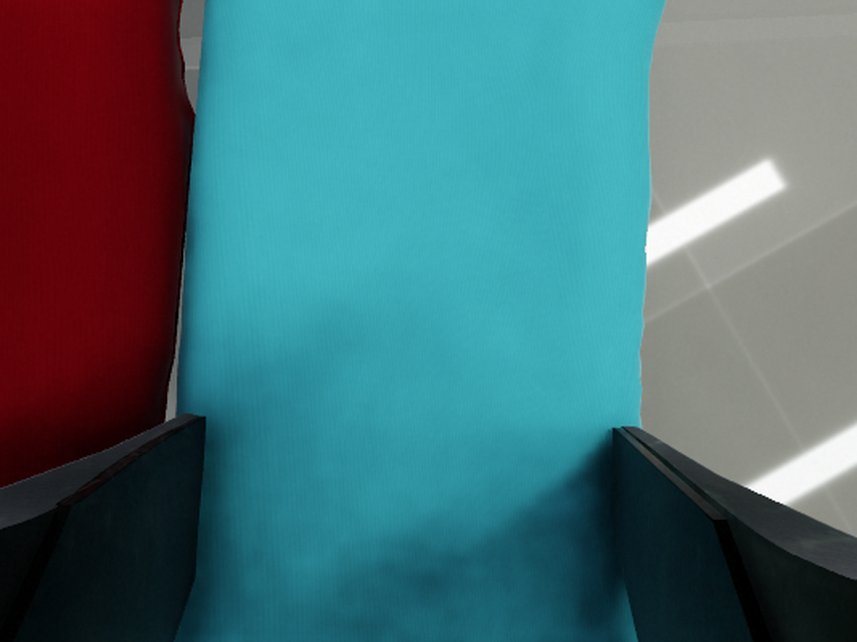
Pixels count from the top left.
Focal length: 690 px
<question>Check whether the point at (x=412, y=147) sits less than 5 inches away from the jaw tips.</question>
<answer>Yes</answer>
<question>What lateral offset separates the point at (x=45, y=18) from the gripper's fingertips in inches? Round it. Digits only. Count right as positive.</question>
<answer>-3</answer>
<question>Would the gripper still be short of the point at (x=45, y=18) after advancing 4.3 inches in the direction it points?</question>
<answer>No</answer>
